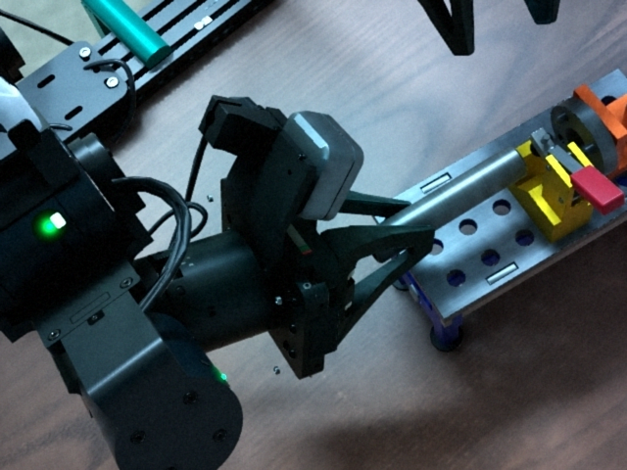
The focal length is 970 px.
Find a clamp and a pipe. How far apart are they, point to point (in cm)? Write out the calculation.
Clamp: at (574, 192), depth ≈ 52.9 cm
Pipe: at (505, 162), depth ≈ 54.4 cm
Difference across the image ≈ 3.9 cm
Depth difference = 54.4 - 52.9 = 1.5 cm
Total distance = √(difference across the image² + depth difference²) = √(3.9² + 1.5²) = 4.2 cm
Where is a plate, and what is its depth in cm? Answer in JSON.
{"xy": [483, 242], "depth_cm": 58.0}
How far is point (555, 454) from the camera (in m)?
0.608
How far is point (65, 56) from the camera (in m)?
0.755
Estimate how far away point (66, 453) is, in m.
0.654
